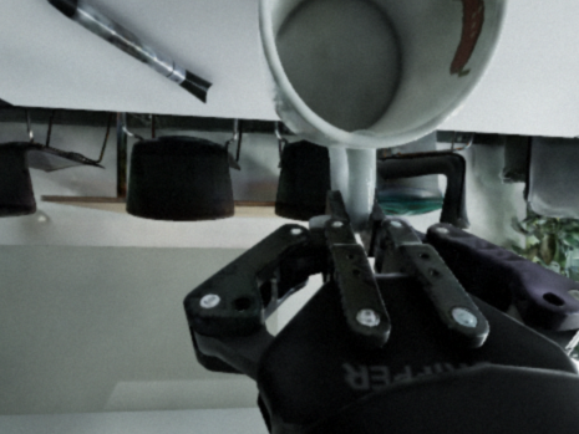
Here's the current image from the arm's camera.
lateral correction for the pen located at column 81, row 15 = left
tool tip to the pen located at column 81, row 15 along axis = 0.088 m
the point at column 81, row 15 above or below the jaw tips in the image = above
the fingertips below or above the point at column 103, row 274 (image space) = above
